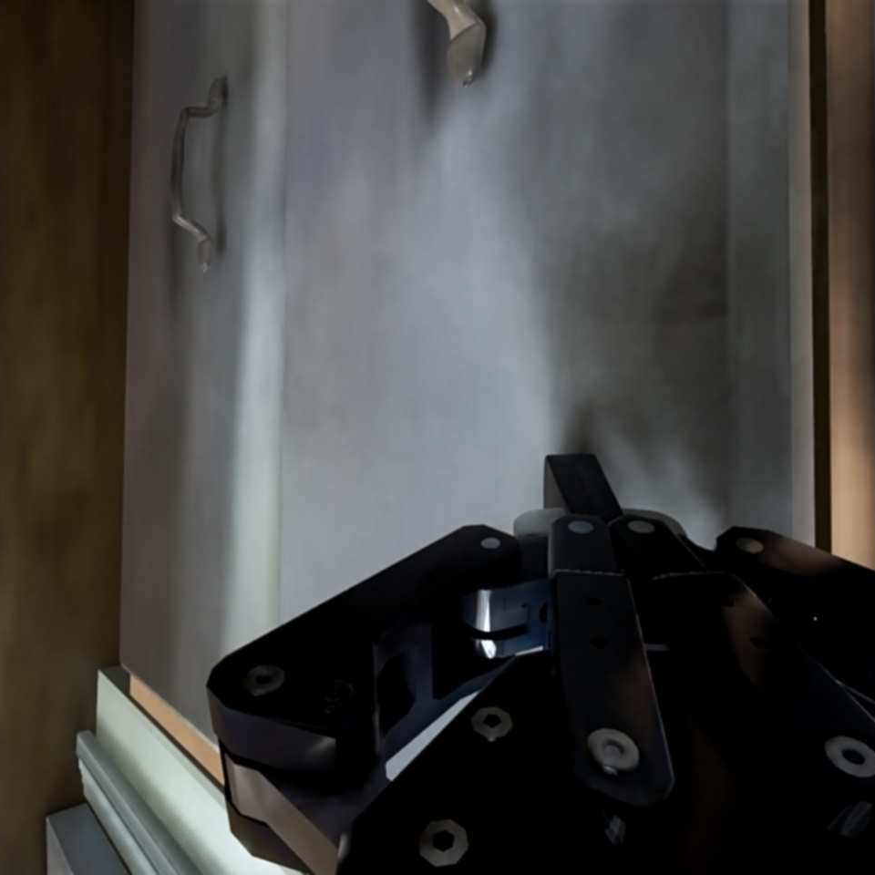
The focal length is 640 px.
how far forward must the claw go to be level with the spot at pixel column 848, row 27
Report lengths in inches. around 1.4 inches
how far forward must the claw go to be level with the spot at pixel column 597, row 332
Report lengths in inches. around 0.7 inches
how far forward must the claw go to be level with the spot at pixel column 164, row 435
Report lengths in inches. around 11.6 inches
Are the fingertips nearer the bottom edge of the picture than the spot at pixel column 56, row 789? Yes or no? no
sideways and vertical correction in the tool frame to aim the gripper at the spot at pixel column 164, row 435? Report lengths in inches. left: 9.8 inches / down: 3.9 inches
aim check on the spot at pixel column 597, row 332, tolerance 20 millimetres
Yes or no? no
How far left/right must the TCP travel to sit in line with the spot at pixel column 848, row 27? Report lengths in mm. right: 68 millimetres
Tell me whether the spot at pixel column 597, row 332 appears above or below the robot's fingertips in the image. above
